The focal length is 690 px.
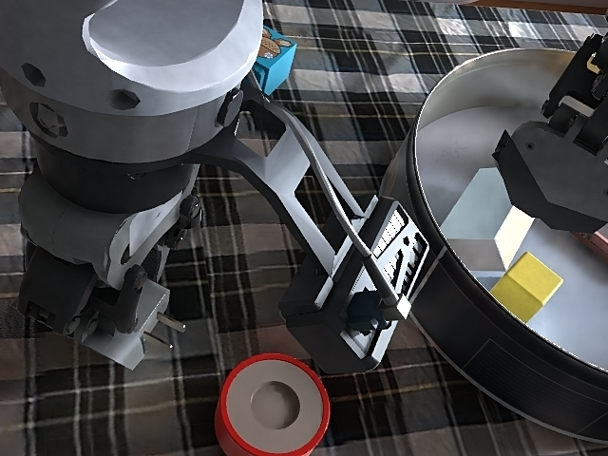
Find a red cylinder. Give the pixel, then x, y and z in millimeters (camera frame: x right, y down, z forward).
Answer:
(259, 416), at (-21, 88, 323)

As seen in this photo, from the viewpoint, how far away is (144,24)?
193mm

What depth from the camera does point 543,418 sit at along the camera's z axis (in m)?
0.373

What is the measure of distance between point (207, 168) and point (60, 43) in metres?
0.270

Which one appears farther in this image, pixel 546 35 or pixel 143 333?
pixel 546 35

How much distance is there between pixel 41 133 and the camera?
0.661ft

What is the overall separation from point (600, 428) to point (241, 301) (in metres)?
0.204

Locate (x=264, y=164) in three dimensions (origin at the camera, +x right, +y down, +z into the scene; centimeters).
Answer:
(-1.3, -2.1, 23.3)

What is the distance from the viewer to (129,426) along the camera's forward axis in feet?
1.076

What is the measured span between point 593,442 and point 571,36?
15.21 inches

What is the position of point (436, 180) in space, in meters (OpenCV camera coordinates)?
(0.089, -0.032, 0.466)

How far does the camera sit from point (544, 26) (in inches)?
24.46

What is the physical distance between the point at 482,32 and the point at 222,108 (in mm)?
442

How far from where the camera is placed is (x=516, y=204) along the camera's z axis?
1.128 feet

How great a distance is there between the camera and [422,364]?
38.4 centimetres

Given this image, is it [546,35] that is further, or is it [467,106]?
[546,35]

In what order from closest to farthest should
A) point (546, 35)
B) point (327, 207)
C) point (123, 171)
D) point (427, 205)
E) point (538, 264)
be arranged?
point (123, 171), point (427, 205), point (538, 264), point (327, 207), point (546, 35)

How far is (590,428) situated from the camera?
1.209 feet
